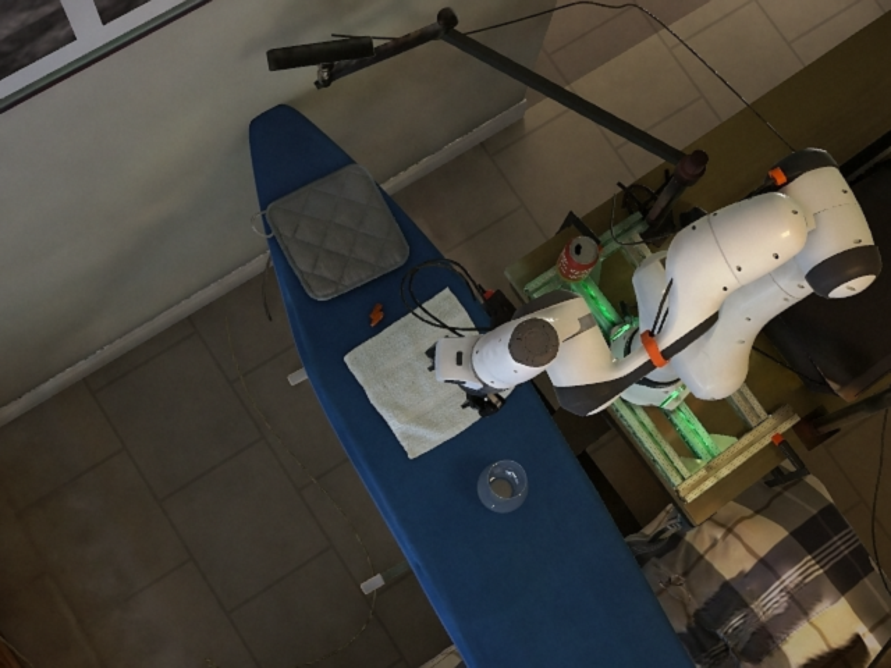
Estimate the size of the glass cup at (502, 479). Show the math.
Real span ≈ 9.8 cm
Endpoints: (502, 460), (502, 513)
Apparent span = 513 - 460 = 53 px
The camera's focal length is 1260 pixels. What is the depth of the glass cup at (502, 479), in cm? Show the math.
Distance = focal length * real span / apparent span = 1260 * 9.8 / 53 = 233.0 cm
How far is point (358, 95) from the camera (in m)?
2.56
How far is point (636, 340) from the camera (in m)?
2.16
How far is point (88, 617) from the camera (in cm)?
299.4
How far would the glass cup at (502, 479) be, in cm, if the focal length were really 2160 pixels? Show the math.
Distance = focal length * real span / apparent span = 2160 * 9.8 / 53 = 399.4 cm
